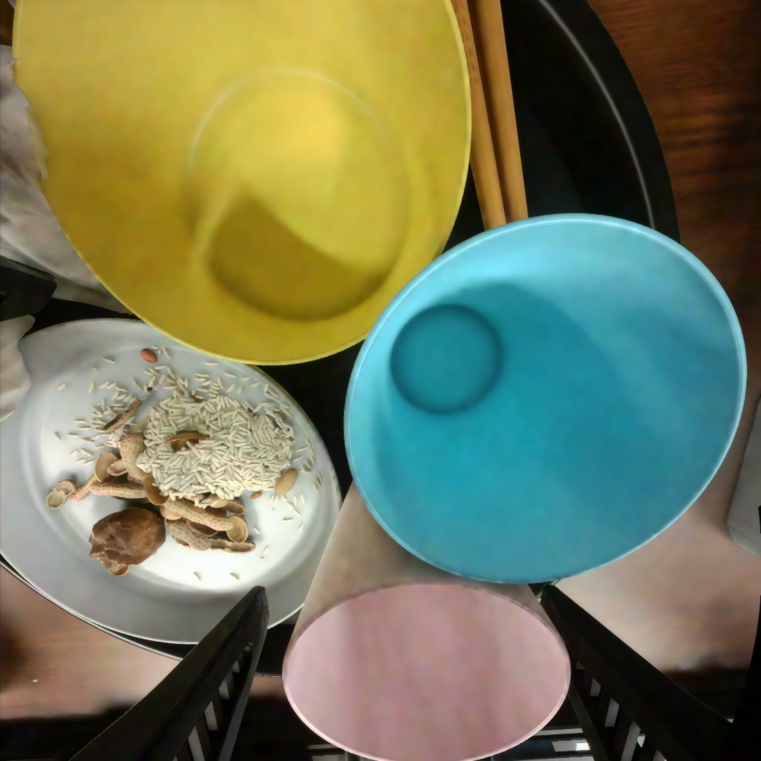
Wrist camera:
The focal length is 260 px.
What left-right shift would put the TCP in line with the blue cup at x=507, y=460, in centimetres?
Best guess: 3.8 centimetres right.
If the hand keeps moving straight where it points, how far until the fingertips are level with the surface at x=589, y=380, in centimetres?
Something like 1.1 centimetres.
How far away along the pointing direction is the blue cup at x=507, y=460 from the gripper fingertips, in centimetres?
That'd be 1.7 centimetres.
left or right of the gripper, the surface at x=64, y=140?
Confirmed: left.
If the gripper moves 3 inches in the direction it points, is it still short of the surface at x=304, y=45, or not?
No.
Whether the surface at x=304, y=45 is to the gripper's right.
No.
